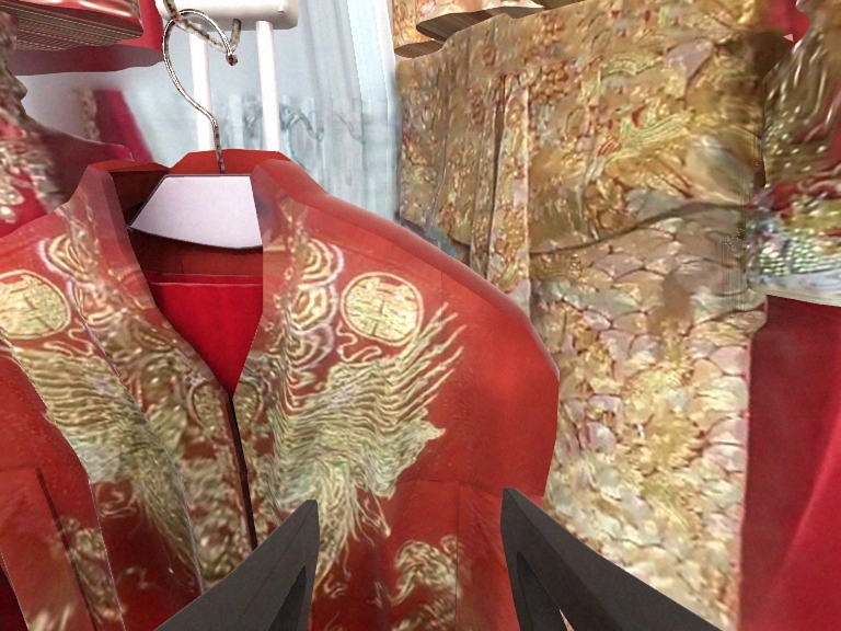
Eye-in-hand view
- the surface at (723, 405) lateral offset from the gripper axis: right: 22.9 centimetres
- wrist-cam gripper alignment to the surface at (568, 254): right: 13.5 centimetres, up: 3.4 centimetres
- the surface at (768, 159) lateral side relative to the gripper: right
- gripper advance to level with the surface at (723, 405): 15.6 centimetres
